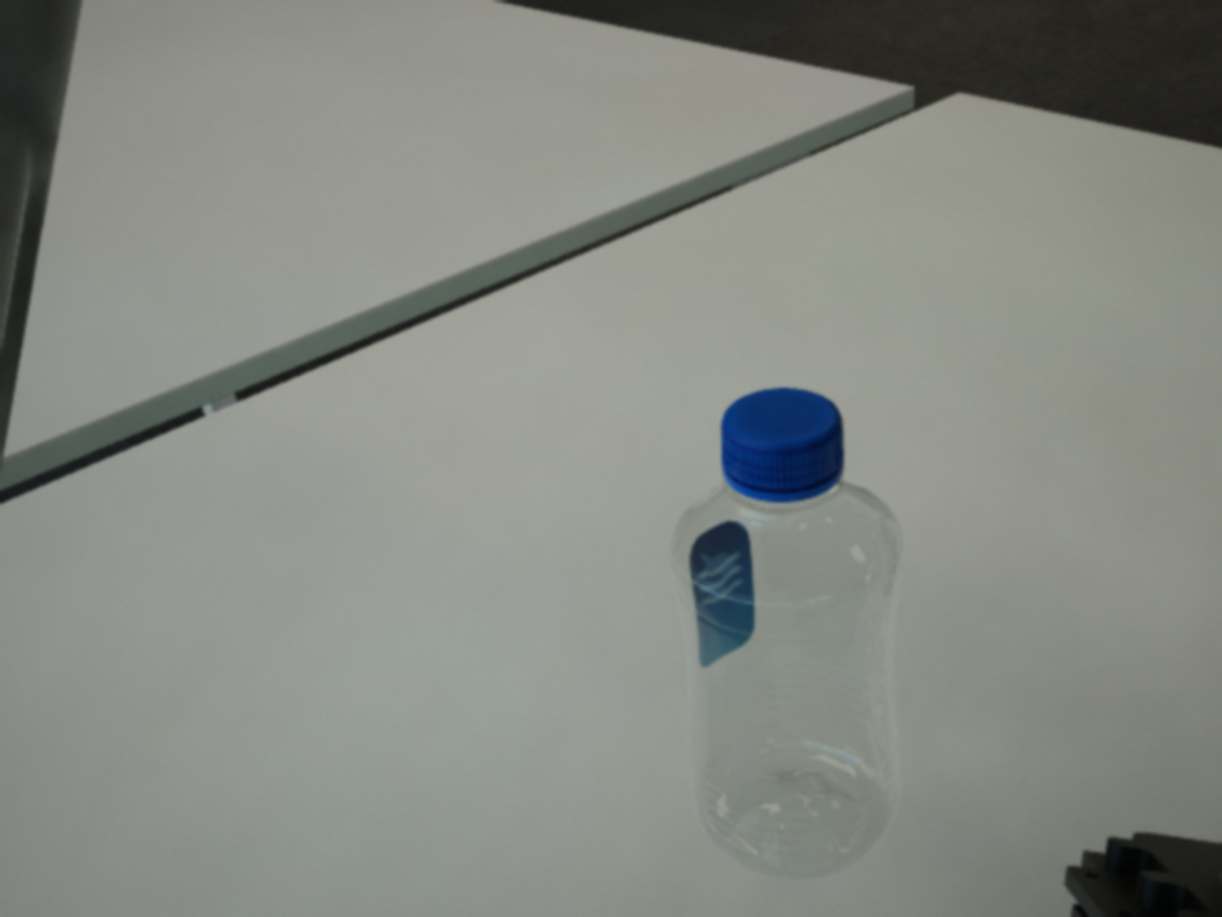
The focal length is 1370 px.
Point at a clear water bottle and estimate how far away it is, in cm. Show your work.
Pixel: (806, 751)
Opposite edges: (687, 679), (893, 673)
Size in pixels = √((893 − 687)² + (679 − 673)²) = 206 px
Actual size ≈ 5.7 cm
Distance = focal length × actual size ÷ size in pixels = 1370 × 5.7 ÷ 206 = 37.9 cm
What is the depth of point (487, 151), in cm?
98.8
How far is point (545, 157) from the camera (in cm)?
96.7
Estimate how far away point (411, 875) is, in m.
0.427
